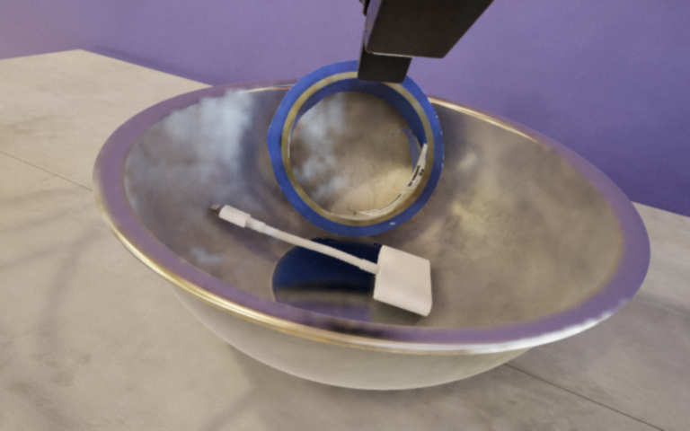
Tell me the distance from the viewpoint to the white adapter cable at (405, 289).
(A) 181 millimetres
(B) 332 millimetres
(C) 99 millimetres
(D) 607 millimetres
A
Tell me the distance from the viewpoint to the blue tape at (337, 82).
(A) 208 millimetres
(B) 841 millimetres
(C) 418 millimetres
(D) 1694 millimetres
A
Tell me the distance from the viewpoint to point (590, 12).
(A) 289 millimetres
(B) 135 millimetres
A
Tell me the distance from the viewpoint to point (620, 52).
(A) 157 millimetres
(B) 294 millimetres
B
Tell me the distance from the viewpoint to point (512, 206).
(A) 436 millimetres
(B) 203 millimetres
B
Tell me the distance from the viewpoint to point (250, 12).
(A) 664 millimetres
(B) 234 millimetres
(C) 394 millimetres
C
